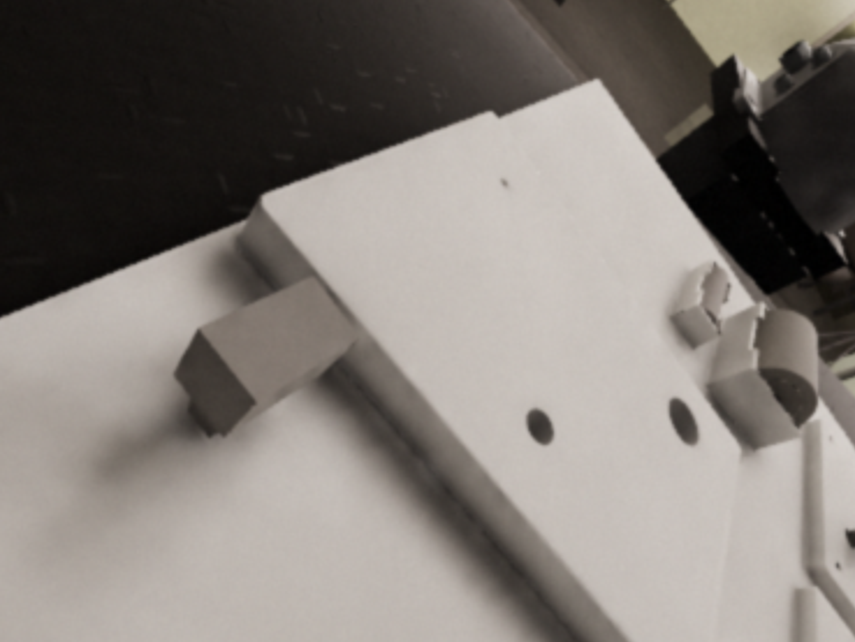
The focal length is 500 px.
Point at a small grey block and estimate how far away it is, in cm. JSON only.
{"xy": [249, 376], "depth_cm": 6.7}
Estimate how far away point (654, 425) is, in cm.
15.4
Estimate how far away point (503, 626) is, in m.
0.109
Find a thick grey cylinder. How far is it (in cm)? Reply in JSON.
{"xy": [791, 337], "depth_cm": 22.5}
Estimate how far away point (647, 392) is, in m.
0.159
